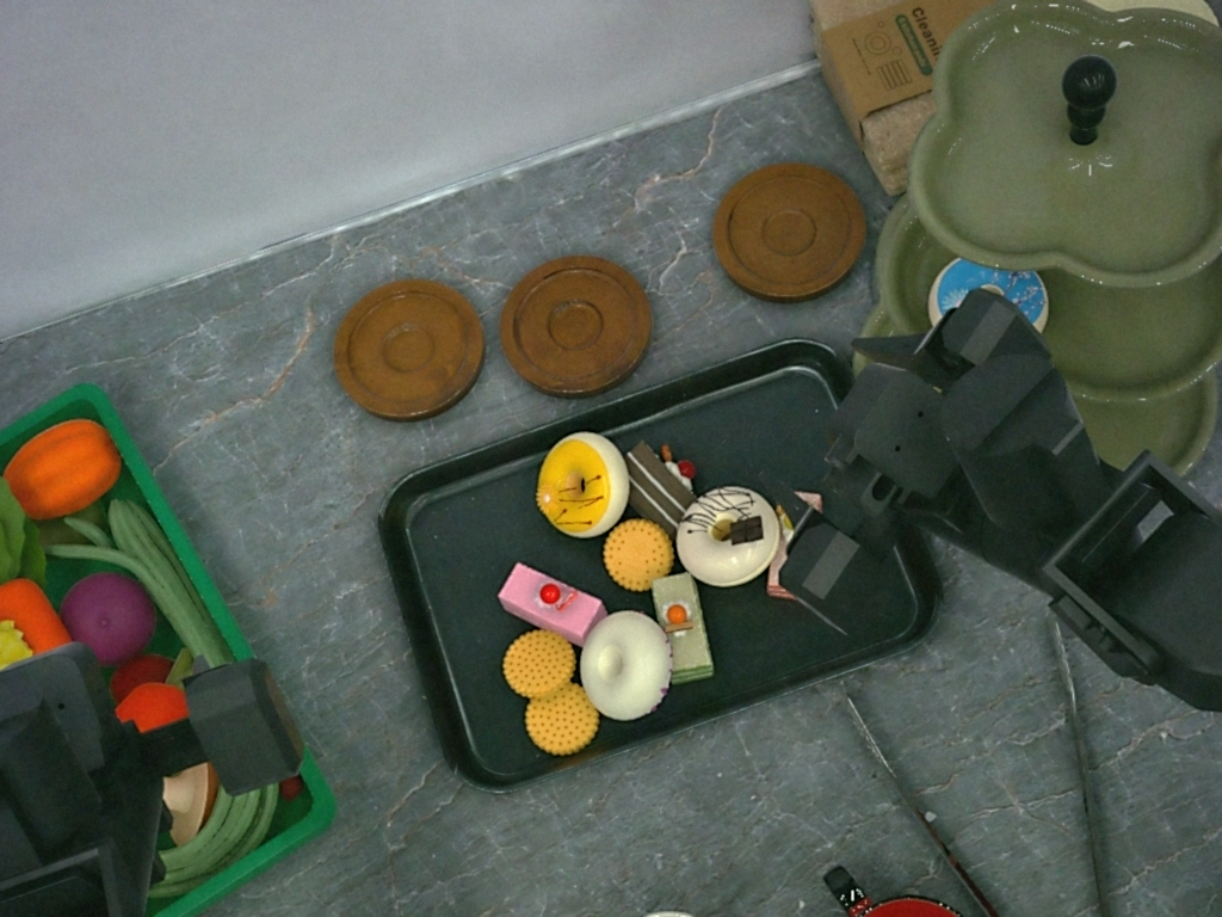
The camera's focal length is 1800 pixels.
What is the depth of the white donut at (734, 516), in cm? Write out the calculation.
Physical span ≈ 6.8 cm
Opposite edges: (691, 574), (764, 500)
Span in the image = sqrt((764 - 691)^2 + (574 - 500)^2) = 104 px
Distance = focal length * physical span / span in the image = 1800 * 6.8 / 104 = 117.7 cm
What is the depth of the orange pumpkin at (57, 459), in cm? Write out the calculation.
Physical span ≈ 5.8 cm
Opposite edges: (40, 433), (88, 504)
Span in the image = sqrt((88 - 40)^2 + (504 - 433)^2) = 86 px
Distance = focal length * physical span / span in the image = 1800 * 5.8 / 86 = 121.4 cm
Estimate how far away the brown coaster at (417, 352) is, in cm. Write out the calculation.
Physical span ≈ 11.1 cm
Opposite edges: (356, 404), (464, 296)
Span in the image = sqrt((464 - 356)^2 + (404 - 296)^2) = 153 px
Distance = focal length * physical span / span in the image = 1800 * 11.1 / 153 = 130.6 cm
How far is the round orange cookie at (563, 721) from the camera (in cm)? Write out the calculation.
Physical span ≈ 4.1 cm
Opposite edges: (552, 695), (576, 752)
Span in the image = sqrt((576 - 552)^2 + (752 - 695)^2) = 62 px
Distance = focal length * physical span / span in the image = 1800 * 4.1 / 62 = 119.0 cm
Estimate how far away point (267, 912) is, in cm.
117.9
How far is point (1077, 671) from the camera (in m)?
1.171
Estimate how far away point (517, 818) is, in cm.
118.1
